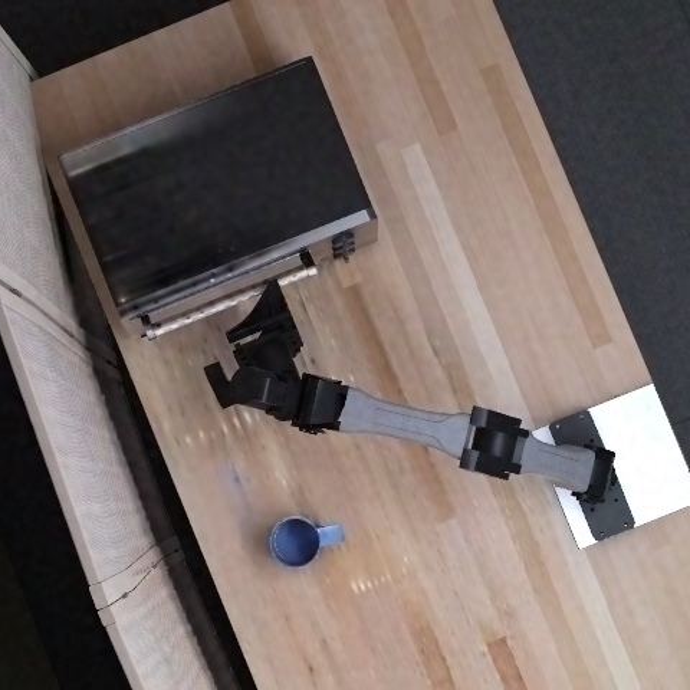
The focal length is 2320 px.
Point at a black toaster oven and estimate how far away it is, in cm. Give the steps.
Location: (201, 222)
Edge pixels: (93, 251), (349, 150)
Apparent size = sqrt((349 - 93)^2 + (251 - 150)^2) = 275 px
Real size: about 41.2 cm
Distance from the camera = focal length * real size / apparent size = 2320 * 41.2 / 275 = 347.6 cm
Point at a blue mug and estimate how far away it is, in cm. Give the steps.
Location: (291, 535)
Edge pixels: (306, 519), (306, 564)
Apparent size = 564 - 519 = 45 px
Real size: about 7.2 cm
Distance from the camera = focal length * real size / apparent size = 2320 * 7.2 / 45 = 371.2 cm
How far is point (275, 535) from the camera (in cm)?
366.9
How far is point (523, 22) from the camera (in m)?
4.496
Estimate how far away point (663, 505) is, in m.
3.647
